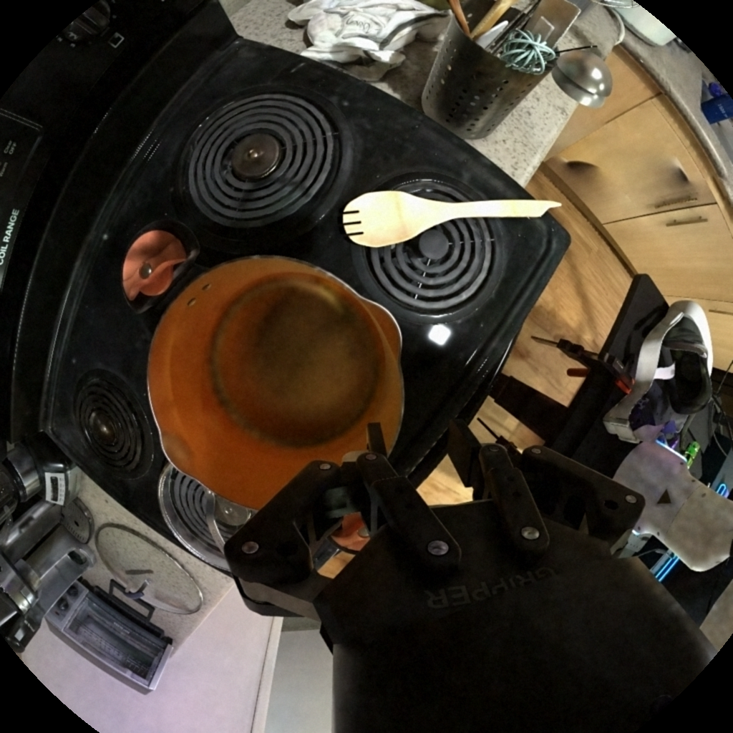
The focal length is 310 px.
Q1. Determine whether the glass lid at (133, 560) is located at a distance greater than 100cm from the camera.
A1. no

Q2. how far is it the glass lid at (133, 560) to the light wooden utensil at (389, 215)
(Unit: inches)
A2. approx 32.0in

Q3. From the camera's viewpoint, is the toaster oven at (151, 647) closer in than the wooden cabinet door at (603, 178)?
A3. yes

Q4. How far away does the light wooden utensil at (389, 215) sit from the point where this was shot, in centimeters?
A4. Depth: 31.4cm.

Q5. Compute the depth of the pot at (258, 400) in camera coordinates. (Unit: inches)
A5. Estimated at 14.4in.

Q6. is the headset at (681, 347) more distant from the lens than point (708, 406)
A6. no

